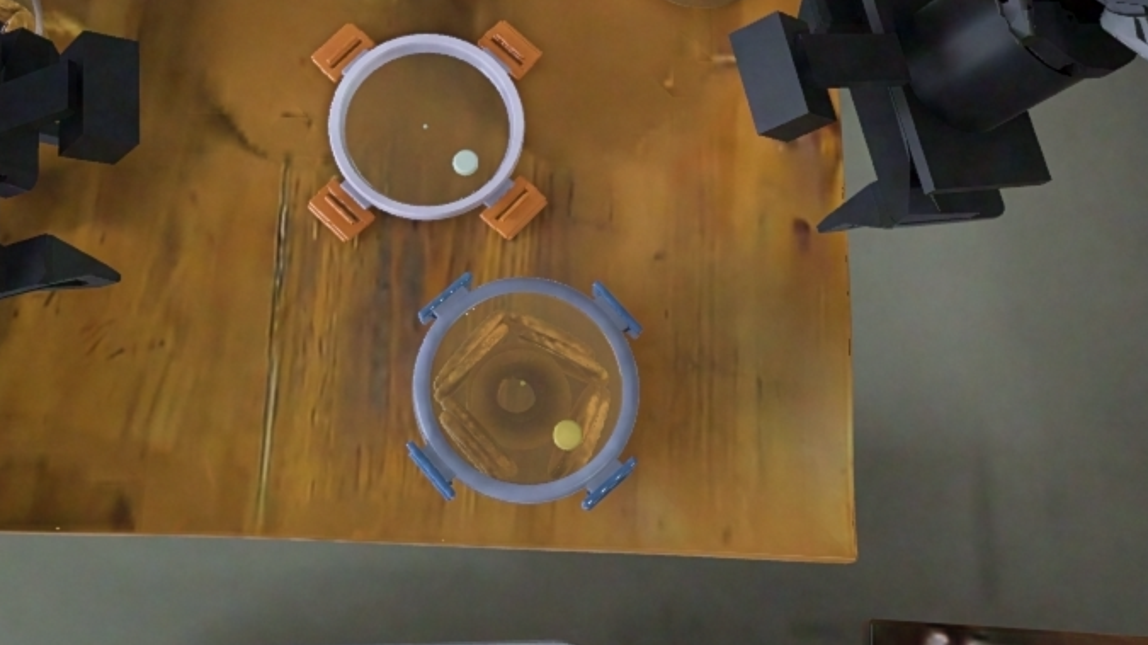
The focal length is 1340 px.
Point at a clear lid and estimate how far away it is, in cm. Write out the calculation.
Pixel: (545, 407)
Edge pixels: (413, 382), (639, 398)
Span in pixels = √((639 − 413)² + (398 − 382)²) = 227 px
Physical span ≈ 11.8 cm
Depth = focal length × physical span ÷ span in pixels = 1340 × 11.8 ÷ 227 = 69.7 cm
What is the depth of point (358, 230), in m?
0.797
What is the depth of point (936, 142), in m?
0.532
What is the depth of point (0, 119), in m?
0.506
